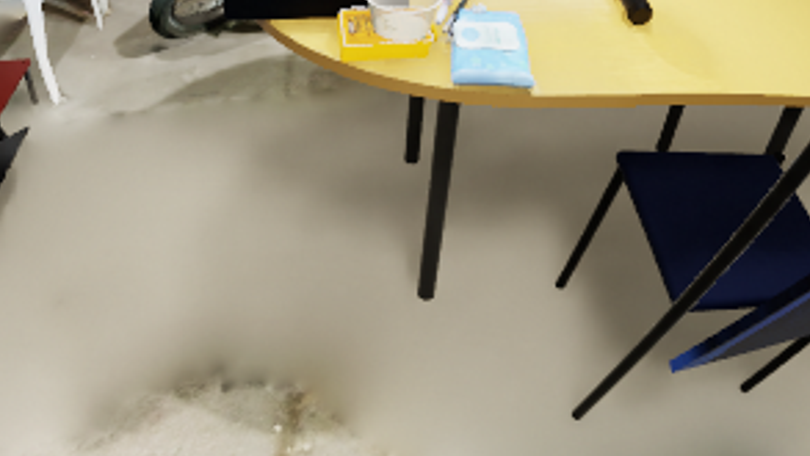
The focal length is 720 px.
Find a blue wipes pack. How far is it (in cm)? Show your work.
Location: (474, 62)
Opposite edges: (450, 46), (527, 46)
Apparent size = 527 - 450 = 77 px
True size ≈ 11.1 cm
Distance from the camera = focal length · true size / apparent size = 720 · 11.1 / 77 = 103.8 cm
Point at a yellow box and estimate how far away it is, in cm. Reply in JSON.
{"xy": [363, 45], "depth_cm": 97.5}
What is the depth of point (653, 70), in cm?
103.3
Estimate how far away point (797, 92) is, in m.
1.031
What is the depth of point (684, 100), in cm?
100.6
